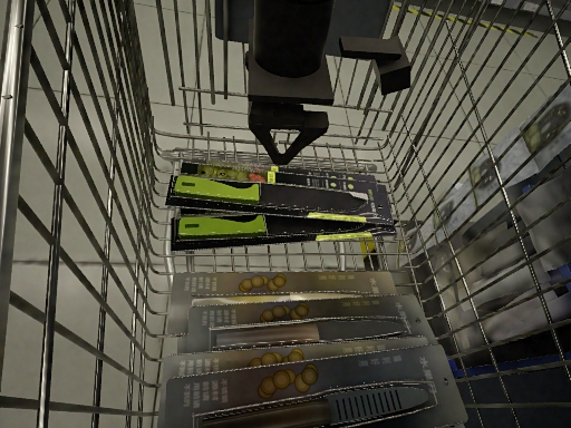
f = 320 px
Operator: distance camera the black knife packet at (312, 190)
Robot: 19.1 inches
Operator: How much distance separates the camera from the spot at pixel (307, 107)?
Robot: 51.1 inches
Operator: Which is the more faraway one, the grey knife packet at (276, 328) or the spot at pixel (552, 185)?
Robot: the spot at pixel (552, 185)
